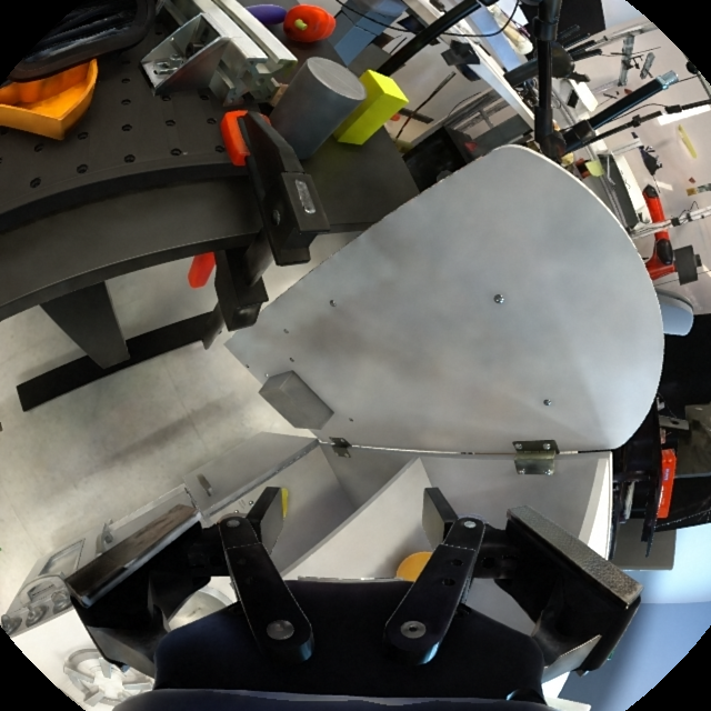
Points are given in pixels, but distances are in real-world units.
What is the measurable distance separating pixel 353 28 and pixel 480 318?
64.0 cm

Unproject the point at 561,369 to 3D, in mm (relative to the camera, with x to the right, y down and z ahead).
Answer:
(141, 10, 178)

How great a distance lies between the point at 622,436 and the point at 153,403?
887mm

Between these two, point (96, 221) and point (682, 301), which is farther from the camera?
point (682, 301)

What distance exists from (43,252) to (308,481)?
51.6 cm

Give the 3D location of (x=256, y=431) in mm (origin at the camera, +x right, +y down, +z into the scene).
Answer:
(-285, 218, 832)

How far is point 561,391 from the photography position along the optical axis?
190 millimetres

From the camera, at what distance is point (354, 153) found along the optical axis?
8.53 inches

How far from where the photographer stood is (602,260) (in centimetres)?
11.7

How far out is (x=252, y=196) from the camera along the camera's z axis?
154 millimetres

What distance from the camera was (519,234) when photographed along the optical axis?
0.137 m

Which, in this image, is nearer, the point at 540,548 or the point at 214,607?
the point at 540,548

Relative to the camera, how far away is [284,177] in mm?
114

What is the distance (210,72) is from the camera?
11.7 centimetres

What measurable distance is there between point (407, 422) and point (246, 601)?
30.0 centimetres

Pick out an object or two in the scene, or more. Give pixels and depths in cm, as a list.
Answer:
- gray cylinder [321, 94]: 12.5 cm
- black clamp [279, 200]: 11.9 cm
- cabinet door [518, 243]: 14.1 cm

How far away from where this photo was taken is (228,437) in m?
0.778
